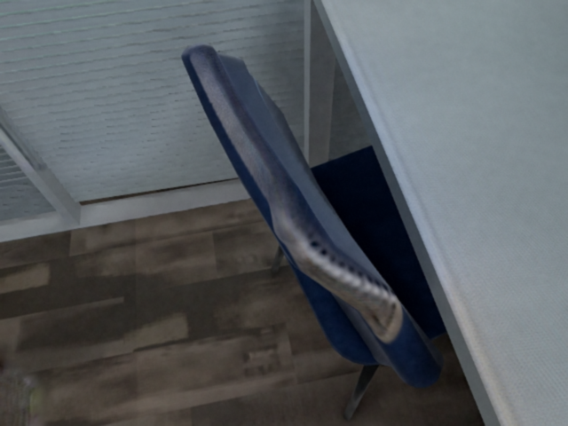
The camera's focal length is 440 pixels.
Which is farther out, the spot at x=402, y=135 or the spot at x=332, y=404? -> The spot at x=332, y=404 is further away.
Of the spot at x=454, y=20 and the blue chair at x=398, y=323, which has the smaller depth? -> Should be the blue chair at x=398, y=323.
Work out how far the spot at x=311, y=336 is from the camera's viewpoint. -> 109.7 cm, roughly.
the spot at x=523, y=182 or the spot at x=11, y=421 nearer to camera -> The spot at x=523, y=182 is closest.
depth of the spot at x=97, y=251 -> About 124.8 cm from the camera.
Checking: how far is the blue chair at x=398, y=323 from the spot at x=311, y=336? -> About 73.4 cm.
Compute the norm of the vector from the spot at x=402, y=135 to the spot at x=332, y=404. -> My estimate is 75.6 cm.
